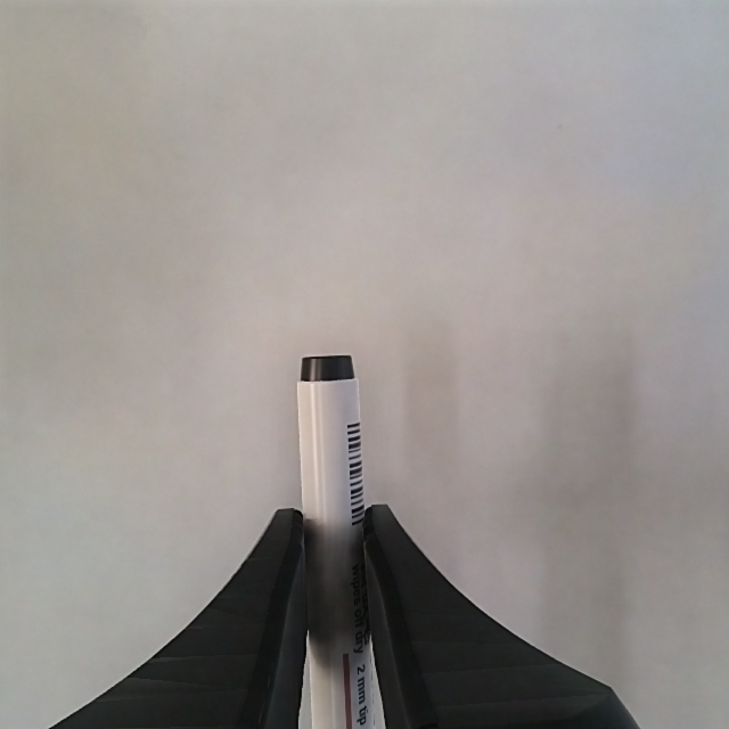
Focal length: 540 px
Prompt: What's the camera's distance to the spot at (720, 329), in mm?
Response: 167 mm

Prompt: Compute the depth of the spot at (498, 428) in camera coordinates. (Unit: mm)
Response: 161 mm

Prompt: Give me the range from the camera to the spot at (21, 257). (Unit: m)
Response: 0.154 m

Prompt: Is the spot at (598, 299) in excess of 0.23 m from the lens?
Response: No

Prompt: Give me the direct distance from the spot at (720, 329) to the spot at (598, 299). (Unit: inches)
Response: 1.6 in

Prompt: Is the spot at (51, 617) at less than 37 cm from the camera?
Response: Yes

